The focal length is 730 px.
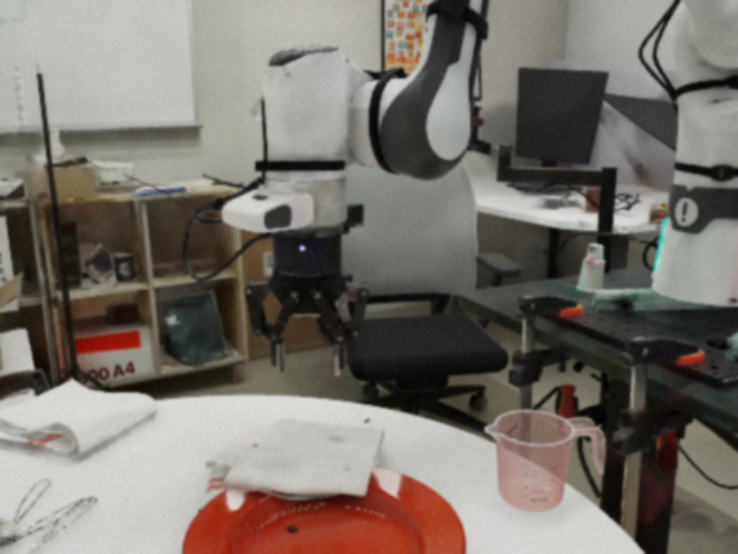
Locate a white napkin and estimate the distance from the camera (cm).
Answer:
(283, 457), 80.3 cm

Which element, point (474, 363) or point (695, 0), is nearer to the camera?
point (695, 0)

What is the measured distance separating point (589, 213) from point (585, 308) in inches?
65.30

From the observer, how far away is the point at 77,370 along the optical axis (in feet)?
8.373

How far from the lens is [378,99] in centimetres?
72.4

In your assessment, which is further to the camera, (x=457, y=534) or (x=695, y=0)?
(x=695, y=0)

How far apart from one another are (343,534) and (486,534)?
0.473ft

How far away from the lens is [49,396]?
1.018 metres

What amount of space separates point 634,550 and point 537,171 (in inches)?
29.59

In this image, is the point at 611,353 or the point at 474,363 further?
the point at 474,363

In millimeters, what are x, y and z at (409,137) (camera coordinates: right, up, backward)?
(39, 133, -698)

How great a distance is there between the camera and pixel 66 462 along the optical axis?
2.891ft

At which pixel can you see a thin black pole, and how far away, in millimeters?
(69, 328), 2511 millimeters

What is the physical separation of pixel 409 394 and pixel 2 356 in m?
1.262

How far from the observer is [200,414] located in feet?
3.303

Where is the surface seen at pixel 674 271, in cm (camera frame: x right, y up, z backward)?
(38.4, 0.7, -91.9)

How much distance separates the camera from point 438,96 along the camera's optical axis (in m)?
0.700

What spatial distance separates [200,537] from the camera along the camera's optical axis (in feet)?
2.213

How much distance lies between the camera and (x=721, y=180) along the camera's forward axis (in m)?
0.858

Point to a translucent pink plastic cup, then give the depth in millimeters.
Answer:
(546, 459), 739 millimeters
